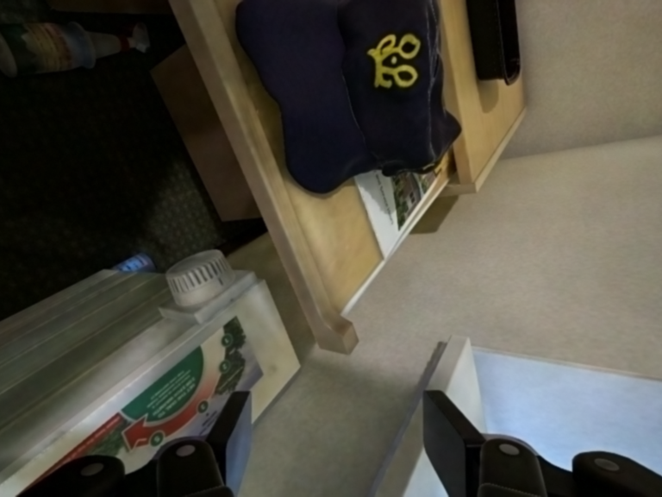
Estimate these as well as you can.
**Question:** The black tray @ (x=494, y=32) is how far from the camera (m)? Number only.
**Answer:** 0.510

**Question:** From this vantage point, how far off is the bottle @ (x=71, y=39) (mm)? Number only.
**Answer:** 663

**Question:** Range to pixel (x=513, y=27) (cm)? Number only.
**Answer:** 59.9

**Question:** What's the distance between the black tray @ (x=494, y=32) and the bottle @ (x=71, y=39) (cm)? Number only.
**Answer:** 77.5

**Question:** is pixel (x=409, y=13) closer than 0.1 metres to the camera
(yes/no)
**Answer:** No.

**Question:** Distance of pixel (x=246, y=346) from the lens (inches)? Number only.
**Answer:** 13.4

